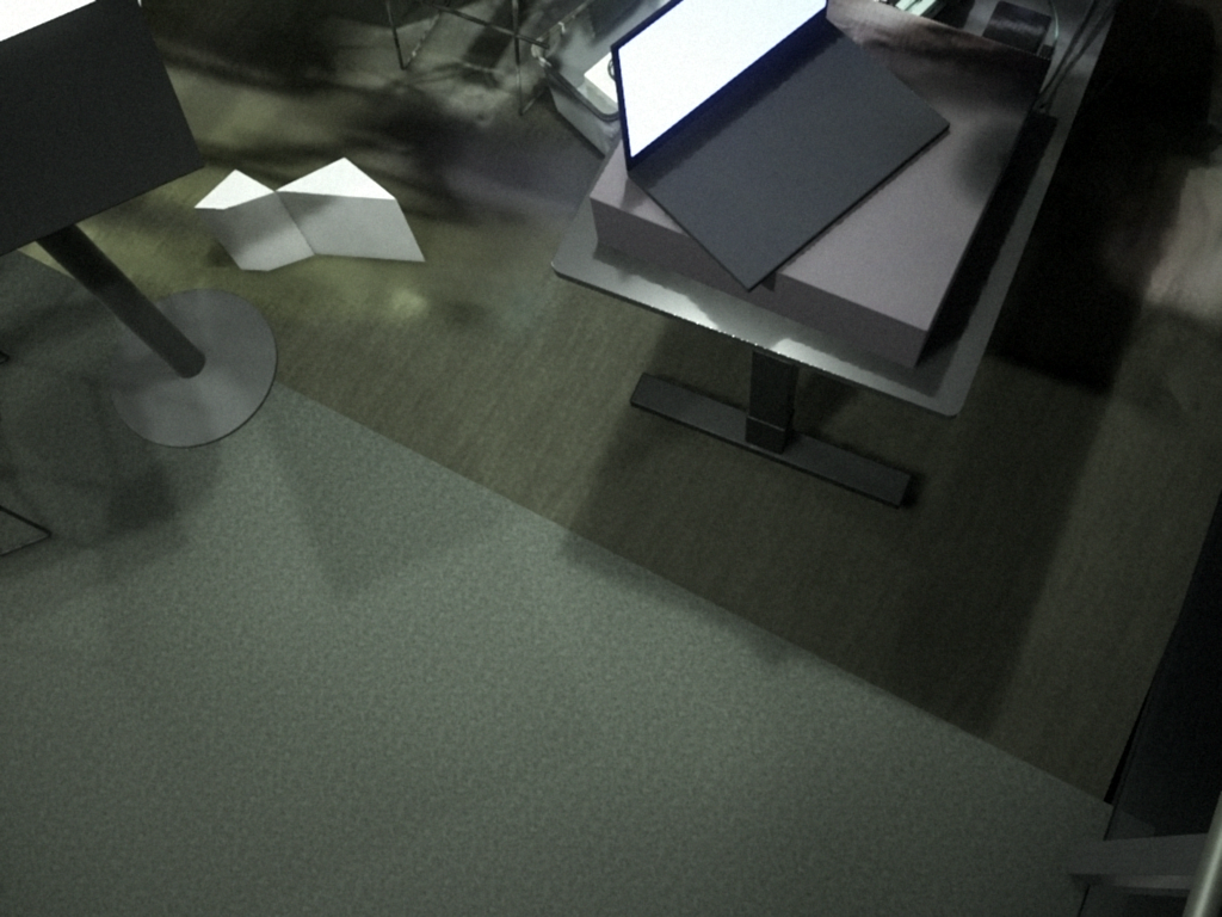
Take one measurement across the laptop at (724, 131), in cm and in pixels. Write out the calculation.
Actual span ≈ 35.7 cm
Endpoints: (647, 195), (844, 34)
Apparent span = √((844 − 647)² + (195 − 34)²) = 254 px
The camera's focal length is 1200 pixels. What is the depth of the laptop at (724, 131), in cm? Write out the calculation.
Depth = focal length × actual span / apparent span = 1200 × 35.7 / 254 = 168.7 cm
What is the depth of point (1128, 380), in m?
2.476
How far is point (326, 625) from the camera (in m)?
2.443
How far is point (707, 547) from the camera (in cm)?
243.3
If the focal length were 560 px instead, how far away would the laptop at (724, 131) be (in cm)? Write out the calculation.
Depth = focal length × actual span / apparent span = 560 × 35.7 / 254 = 78.7 cm
